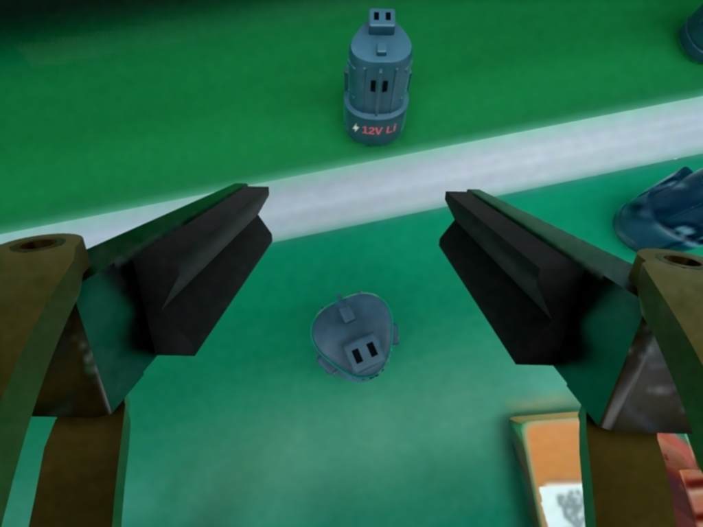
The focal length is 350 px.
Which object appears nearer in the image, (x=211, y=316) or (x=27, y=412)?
(x=27, y=412)

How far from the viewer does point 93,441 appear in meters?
0.05

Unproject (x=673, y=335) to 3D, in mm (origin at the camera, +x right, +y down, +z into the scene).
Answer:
(31, 7, 33)

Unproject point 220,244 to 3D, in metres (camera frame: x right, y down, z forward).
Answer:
(-0.031, -0.005, 0.083)

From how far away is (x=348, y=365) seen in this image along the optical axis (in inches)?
5.69

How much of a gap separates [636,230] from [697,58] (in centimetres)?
18.4

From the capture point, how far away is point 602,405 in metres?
0.05

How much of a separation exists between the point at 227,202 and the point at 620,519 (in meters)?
0.10

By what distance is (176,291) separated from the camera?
65 mm

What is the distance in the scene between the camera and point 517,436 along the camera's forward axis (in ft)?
0.63

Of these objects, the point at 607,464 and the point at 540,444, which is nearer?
the point at 607,464

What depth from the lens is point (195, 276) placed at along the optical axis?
0.248 feet

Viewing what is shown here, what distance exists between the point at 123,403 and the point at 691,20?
0.43 meters

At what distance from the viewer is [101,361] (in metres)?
0.05

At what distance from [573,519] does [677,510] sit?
44 mm

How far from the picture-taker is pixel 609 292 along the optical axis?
53 millimetres

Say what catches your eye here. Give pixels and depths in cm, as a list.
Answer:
- blue cylinder (362, 324): 14.9 cm

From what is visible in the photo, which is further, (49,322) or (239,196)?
(239,196)
